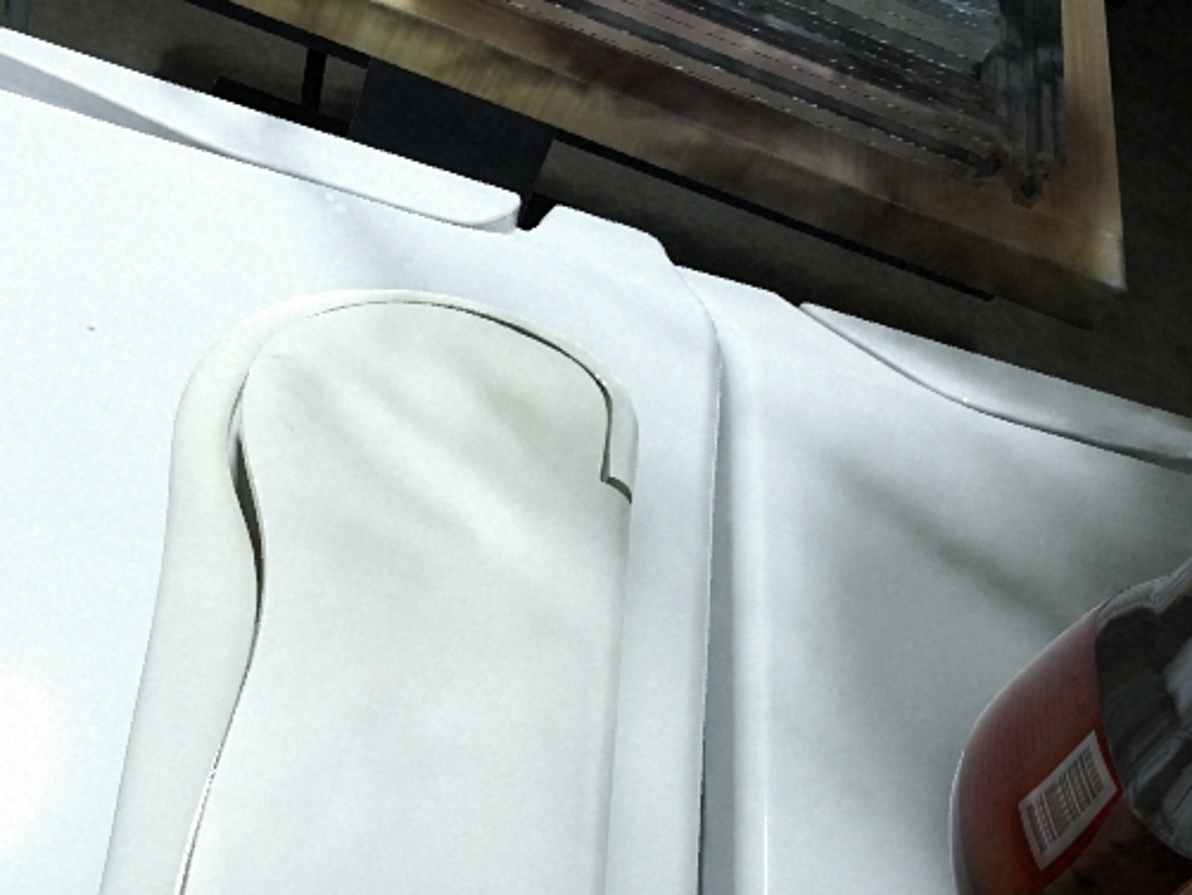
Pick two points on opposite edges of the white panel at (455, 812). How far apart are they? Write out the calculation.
True span: about 10.2 cm
Edge pixels: (213, 775), (607, 836)
Span in the image = sqrt((607 - 213)^2 + (836 - 775)^2) = 399 px
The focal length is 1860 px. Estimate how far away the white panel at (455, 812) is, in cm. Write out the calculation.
Depth = focal length * true span / span in the image = 1860 * 10.2 / 399 = 47.5 cm
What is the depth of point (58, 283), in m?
0.545
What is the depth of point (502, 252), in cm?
61.8
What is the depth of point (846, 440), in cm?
61.9
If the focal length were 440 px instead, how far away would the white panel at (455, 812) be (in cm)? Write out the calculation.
Depth = focal length * true span / span in the image = 440 * 10.2 / 399 = 11.2 cm
